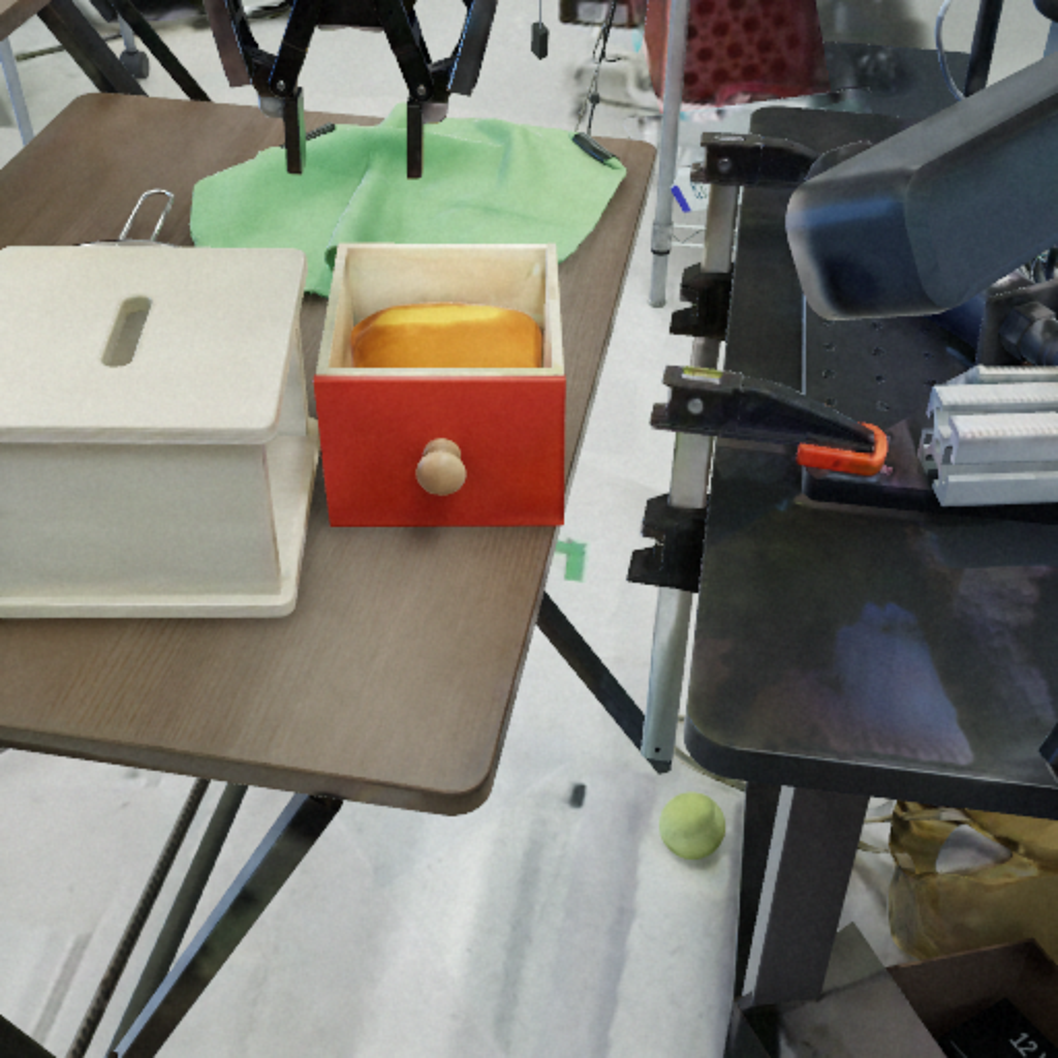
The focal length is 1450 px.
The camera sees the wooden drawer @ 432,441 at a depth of 68.5 centimetres.
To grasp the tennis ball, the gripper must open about 6.3 centimetres.
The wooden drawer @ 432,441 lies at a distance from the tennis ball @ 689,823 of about 80.0 centimetres.
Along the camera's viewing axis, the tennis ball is 139.0 centimetres out.
